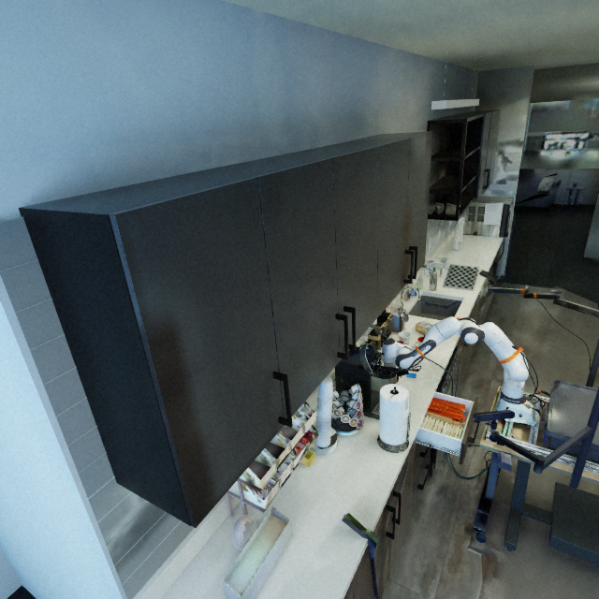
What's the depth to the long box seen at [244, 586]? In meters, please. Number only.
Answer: 1.5
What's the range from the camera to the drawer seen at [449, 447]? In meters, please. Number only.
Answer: 2.3
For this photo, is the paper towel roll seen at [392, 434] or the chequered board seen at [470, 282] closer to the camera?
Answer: paper towel roll
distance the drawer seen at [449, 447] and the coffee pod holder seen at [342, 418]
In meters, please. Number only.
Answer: 0.6
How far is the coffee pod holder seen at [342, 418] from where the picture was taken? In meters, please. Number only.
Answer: 2.2
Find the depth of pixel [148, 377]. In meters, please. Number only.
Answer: 0.9
